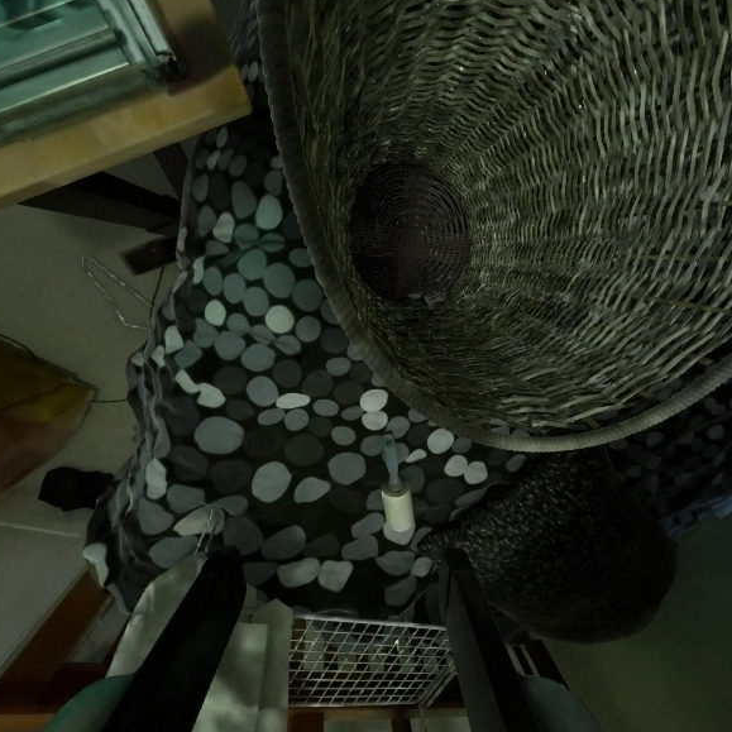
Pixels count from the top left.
Query: Distance of the white wire rack at (311, 616) from the lens? In metres, please. Leave out the unit.
Result: 0.410
Query: How far into the scene is the spot at pixel (539, 158), counting from the camera? In metres, please. Leave out the unit.
Result: 0.238
Query: Need depth of the dark speckled pillow at (534, 556) from the camera. In metres, please. Leave out the unit.
Result: 0.495
Query: For this image, determine the depth of the wicker basket at (311, 53). In metres, please. Leave out the unit.
Result: 0.090
Query: Distance from camera: which is greater, the spot at pixel (225, 408) or the spot at pixel (594, 460)?
Result: spot at pixel (594, 460)
Query: If I'm looking through this camera, how far away is the lint roller at (395, 506)? In metres, please. Leave out the unit.
Result: 0.495
Query: Given the spot at pixel (496, 132) and the spot at pixel (36, 698), return the one closer to the camera.
Result: spot at pixel (496, 132)
Query: How much distance separates the camera from the spot at pixel (487, 551)? In metres, please. Leave out the unit.
Result: 0.518
